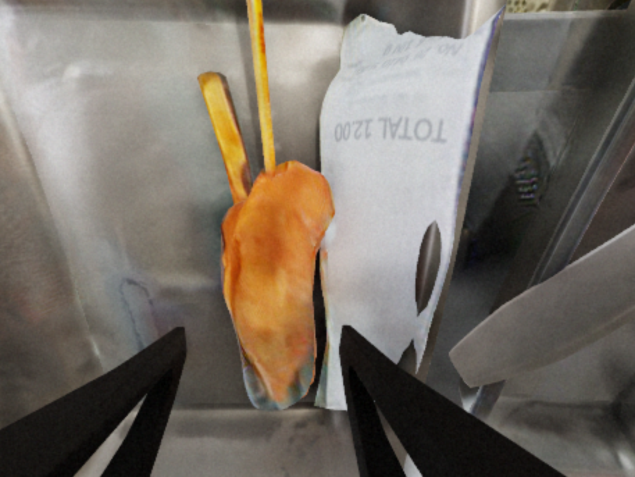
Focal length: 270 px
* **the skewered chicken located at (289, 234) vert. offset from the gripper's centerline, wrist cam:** Up 1.4 inches
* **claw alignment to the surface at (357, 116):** Right 1.4 inches and up 3.3 inches
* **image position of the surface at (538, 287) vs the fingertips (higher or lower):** Higher
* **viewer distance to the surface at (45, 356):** 5.7 inches
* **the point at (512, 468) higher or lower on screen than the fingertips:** Lower
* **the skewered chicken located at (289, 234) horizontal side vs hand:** Right
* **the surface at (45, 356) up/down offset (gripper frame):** Down 1.4 inches
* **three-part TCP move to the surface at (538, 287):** Right 4.6 inches, up 0.7 inches and forward 0.4 inches
